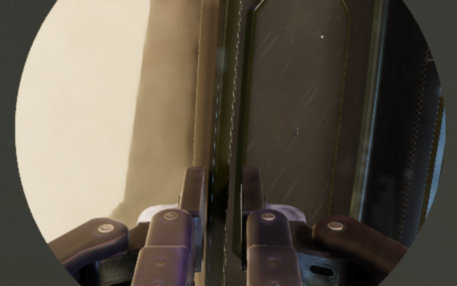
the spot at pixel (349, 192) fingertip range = 127 millimetres
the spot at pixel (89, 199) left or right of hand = left
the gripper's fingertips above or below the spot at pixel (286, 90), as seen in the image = below
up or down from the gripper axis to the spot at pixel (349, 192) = down
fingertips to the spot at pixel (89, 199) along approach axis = 12 millimetres
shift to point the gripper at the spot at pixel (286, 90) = 30 millimetres to the right / 21 millimetres up
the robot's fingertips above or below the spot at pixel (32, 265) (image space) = above
